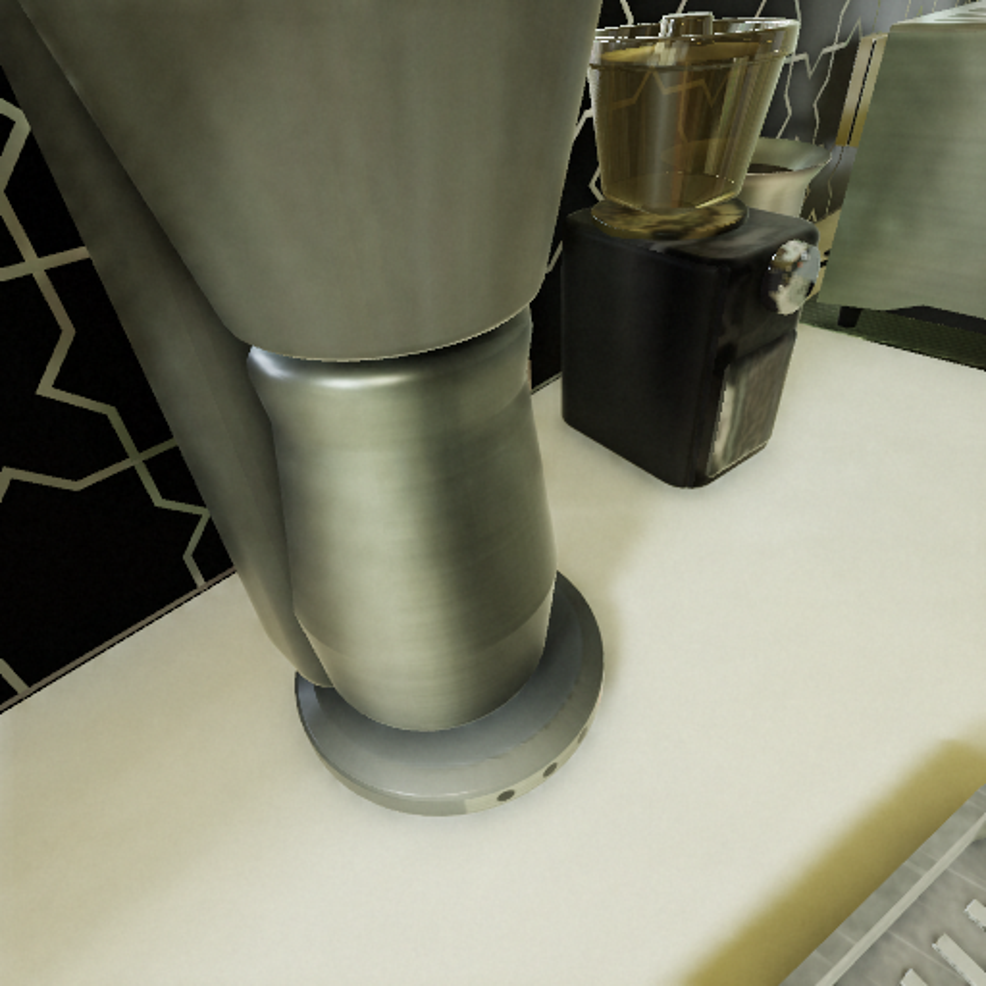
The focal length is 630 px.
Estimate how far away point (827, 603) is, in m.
0.376
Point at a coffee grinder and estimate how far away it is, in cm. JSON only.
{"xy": [646, 301], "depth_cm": 40.5}
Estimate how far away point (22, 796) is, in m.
0.315
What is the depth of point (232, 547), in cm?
27.8
